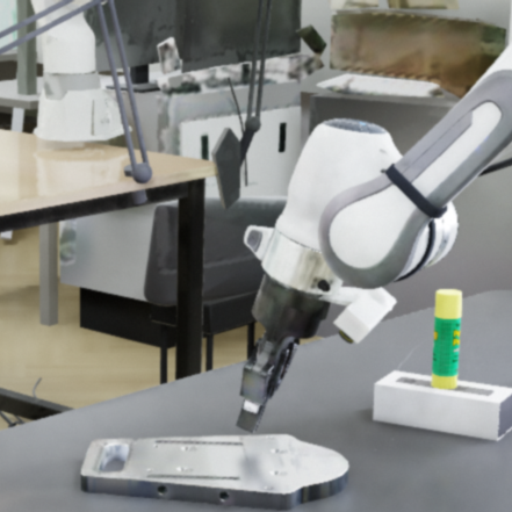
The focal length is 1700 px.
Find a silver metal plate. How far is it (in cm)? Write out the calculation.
Location: (221, 460)
Opposite edges: (81, 472), (348, 472)
Apparent size = 348 - 81 = 267 px
Physical size ≈ 27.9 cm
Depth = focal length · physical size / apparent size = 1700 · 27.9 / 267 = 177.6 cm
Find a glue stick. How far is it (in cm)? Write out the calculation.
Location: (445, 347)
Opposite edges: (443, 388), (447, 319)
Apparent size = √((447 - 443)² + (388 - 319)²) = 69 px
Physical size ≈ 8.3 cm
Depth = focal length · physical size / apparent size = 1700 · 8.3 / 69 = 204.5 cm
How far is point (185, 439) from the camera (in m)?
1.874
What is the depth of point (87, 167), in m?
3.396
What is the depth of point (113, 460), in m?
1.861
